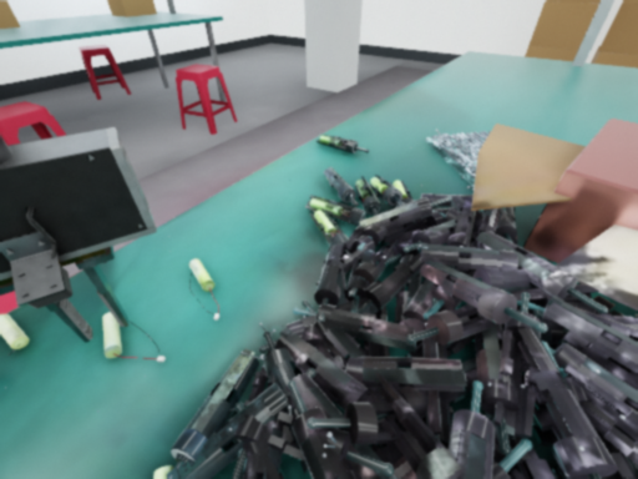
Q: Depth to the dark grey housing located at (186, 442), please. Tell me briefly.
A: 234 millimeters or so.
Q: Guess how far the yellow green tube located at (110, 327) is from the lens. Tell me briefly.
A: 326 millimeters from the camera.
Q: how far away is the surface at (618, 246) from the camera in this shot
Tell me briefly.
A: It's about 329 millimeters away.
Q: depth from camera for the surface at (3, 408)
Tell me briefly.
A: The surface at (3, 408) sits about 279 millimeters away.
